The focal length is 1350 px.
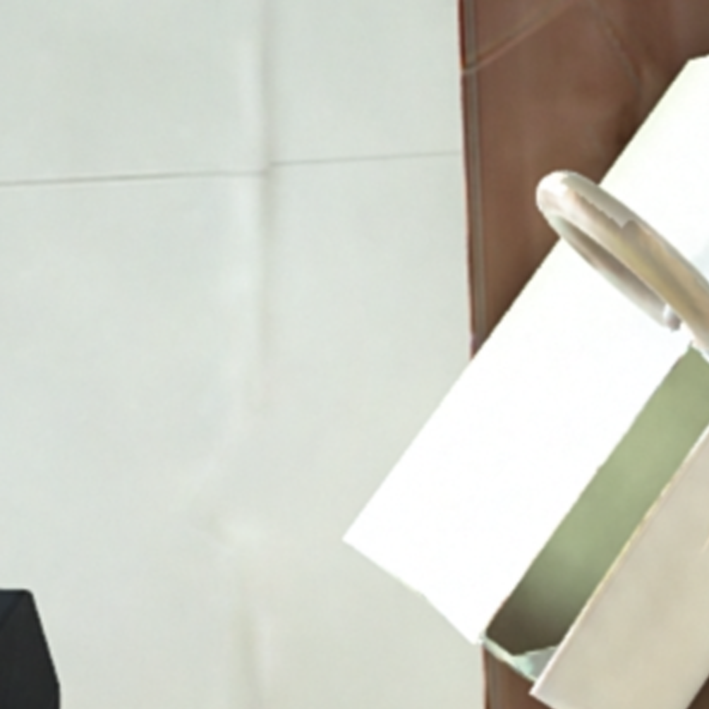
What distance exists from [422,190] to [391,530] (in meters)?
0.980

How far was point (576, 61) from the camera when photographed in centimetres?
29.5

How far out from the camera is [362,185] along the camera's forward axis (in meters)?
1.231

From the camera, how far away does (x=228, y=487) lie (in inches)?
46.98

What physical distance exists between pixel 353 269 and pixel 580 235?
1000mm

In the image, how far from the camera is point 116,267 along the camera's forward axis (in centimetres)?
124.5

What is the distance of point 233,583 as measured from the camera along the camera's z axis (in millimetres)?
1177

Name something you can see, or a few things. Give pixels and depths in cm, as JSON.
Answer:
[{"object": "cream gift box", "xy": [604, 492], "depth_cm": 27.4}]

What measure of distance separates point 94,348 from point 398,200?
303mm

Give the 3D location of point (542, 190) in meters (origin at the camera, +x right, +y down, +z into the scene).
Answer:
(0.029, -0.025, 0.206)

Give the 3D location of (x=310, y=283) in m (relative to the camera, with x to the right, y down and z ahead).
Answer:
(-0.039, -0.064, 1.220)

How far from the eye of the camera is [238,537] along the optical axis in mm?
1184

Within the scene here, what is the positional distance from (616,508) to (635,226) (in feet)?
0.314

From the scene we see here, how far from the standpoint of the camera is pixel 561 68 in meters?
0.295

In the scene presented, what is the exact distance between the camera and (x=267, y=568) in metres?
1.175
